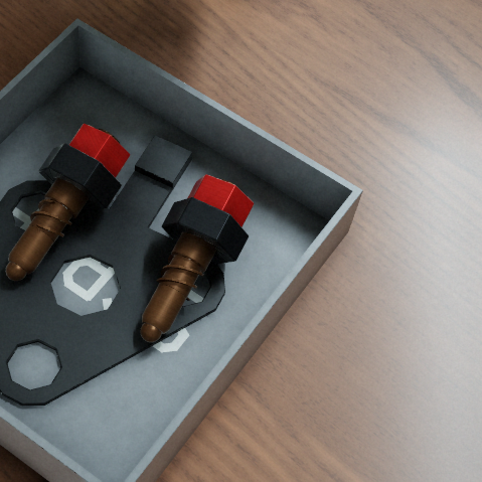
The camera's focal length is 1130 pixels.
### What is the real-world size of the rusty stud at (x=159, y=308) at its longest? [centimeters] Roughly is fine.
6 cm

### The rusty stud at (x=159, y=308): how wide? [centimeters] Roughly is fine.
2 cm

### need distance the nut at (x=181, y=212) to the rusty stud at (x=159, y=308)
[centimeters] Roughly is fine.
5 cm

